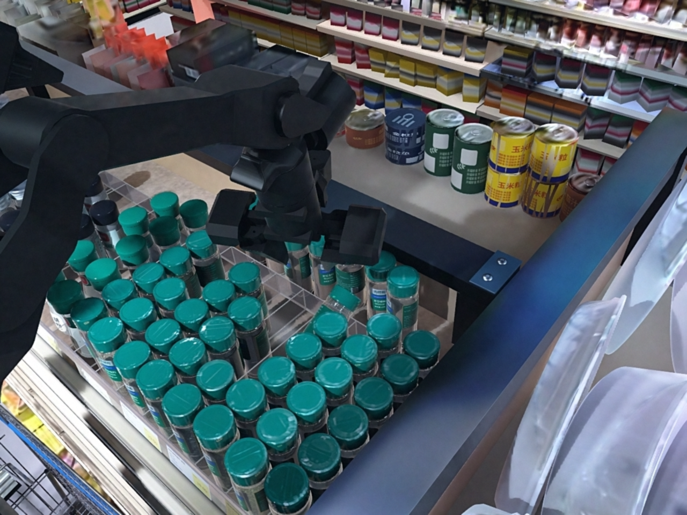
### the depth at the blue rimmed wire shopping cart at column 73, row 479 in millimetres?
1645 millimeters

### the depth at the point at column 387, row 263 in millimetres?
744 millimeters

### the depth at the point at column 525, row 500 in millimetres?
609 millimeters

### the depth at the point at column 301, row 446 in millimetres?
554 millimeters

